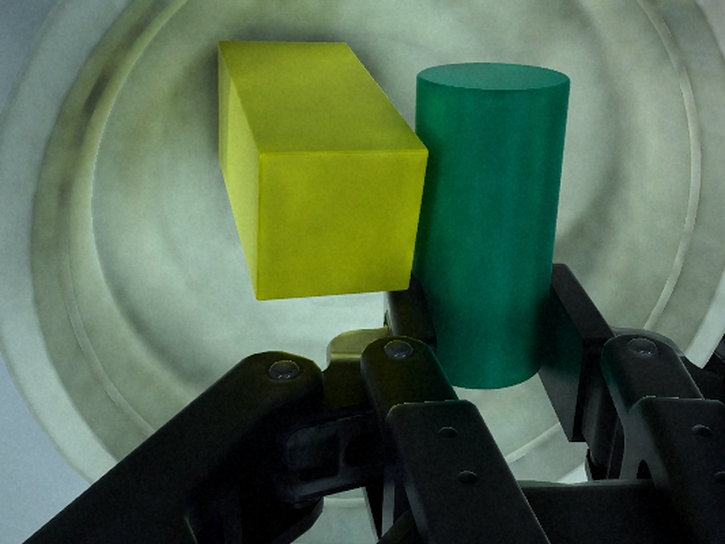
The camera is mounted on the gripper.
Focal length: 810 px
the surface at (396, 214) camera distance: 14.3 cm
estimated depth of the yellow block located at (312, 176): 13.5 cm
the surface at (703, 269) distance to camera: 17.9 cm
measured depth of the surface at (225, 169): 18.1 cm
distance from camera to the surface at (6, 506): 22.9 cm
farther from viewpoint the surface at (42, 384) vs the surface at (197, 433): the surface at (42, 384)
